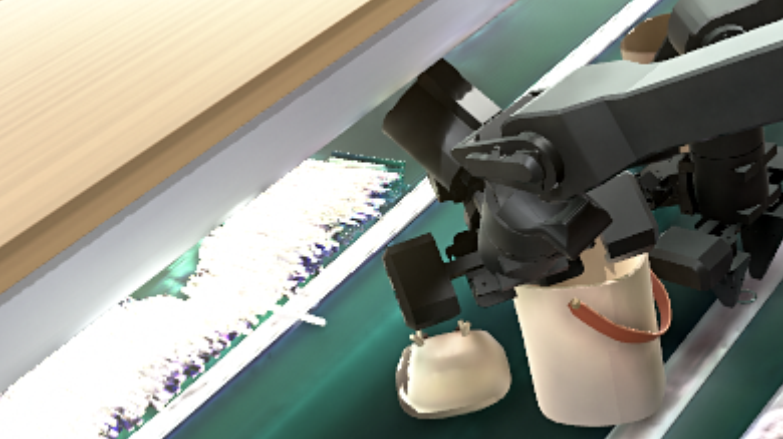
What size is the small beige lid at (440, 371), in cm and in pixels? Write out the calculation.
Real size ≈ 10.1 cm
Opposite edges: (397, 382), (505, 357)
Apparent size = √((505 − 397)² + (382 − 357)²) = 111 px
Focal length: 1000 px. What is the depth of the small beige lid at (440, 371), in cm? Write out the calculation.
Distance = focal length × real size ÷ apparent size = 1000 × 10.1 ÷ 111 = 91.0 cm
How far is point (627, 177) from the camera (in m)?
0.703
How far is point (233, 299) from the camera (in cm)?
116.1
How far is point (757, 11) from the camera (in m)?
0.738
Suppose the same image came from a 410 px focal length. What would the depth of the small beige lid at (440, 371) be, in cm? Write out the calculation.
Distance = focal length × real size ÷ apparent size = 410 × 10.1 ÷ 111 = 37.3 cm
